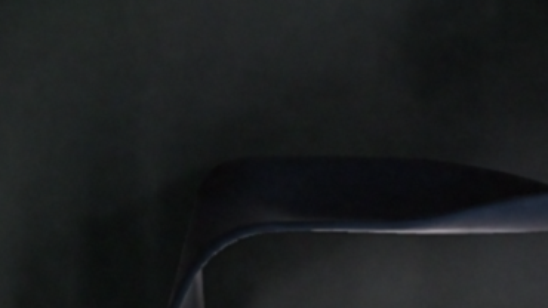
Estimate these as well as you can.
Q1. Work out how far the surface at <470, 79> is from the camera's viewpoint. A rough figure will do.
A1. about 0.11 metres

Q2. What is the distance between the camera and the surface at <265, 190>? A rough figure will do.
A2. about 0.09 metres

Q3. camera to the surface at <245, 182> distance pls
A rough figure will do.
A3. about 0.10 metres

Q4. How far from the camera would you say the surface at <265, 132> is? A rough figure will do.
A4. about 0.10 metres

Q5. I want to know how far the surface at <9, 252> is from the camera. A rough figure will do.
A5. about 0.10 metres

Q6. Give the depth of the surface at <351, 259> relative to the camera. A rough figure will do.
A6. about 0.11 metres

